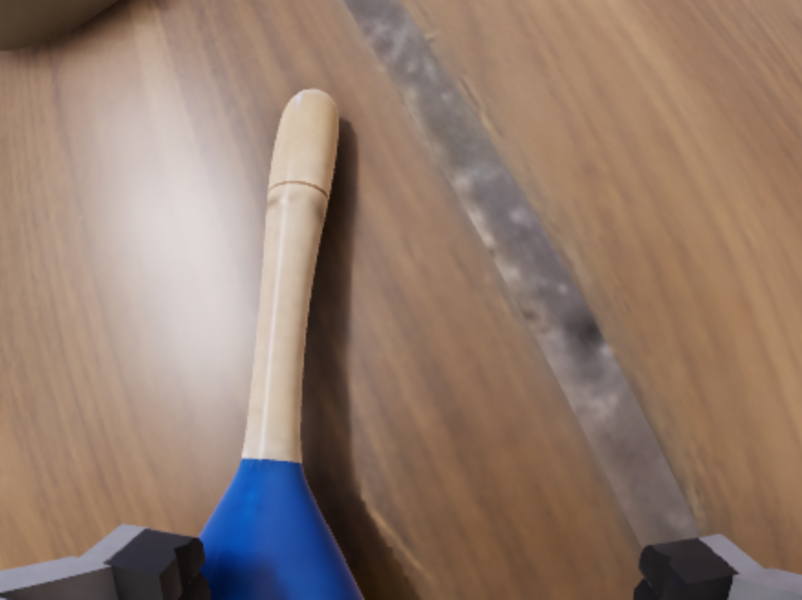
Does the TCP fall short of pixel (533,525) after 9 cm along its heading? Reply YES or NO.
NO
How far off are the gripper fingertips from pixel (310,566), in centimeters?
2.6 cm
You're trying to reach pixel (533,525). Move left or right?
right
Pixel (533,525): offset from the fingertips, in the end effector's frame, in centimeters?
2.9 cm right, 1.2 cm down, 4.8 cm forward
